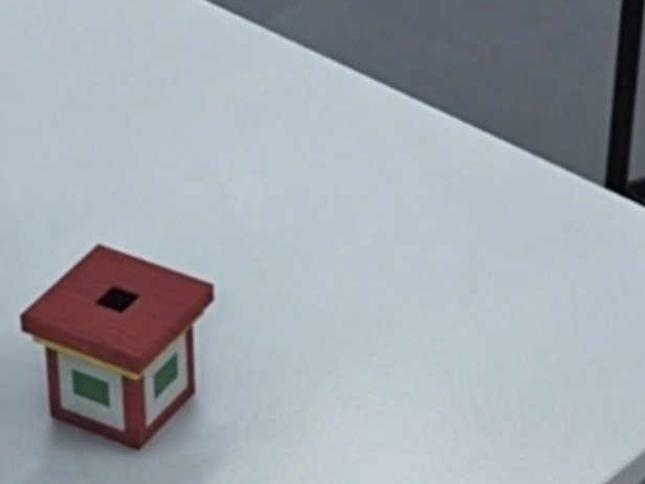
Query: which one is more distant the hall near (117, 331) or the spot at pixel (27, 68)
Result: spot at pixel (27, 68)
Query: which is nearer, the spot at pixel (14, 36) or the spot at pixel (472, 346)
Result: spot at pixel (472, 346)
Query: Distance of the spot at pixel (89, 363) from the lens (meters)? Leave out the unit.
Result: 1.32
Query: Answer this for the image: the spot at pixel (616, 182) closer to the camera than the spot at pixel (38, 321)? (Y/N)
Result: N
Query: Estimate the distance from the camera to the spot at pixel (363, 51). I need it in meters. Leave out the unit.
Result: 3.15
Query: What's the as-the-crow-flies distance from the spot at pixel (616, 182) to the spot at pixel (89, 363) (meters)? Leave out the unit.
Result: 1.54
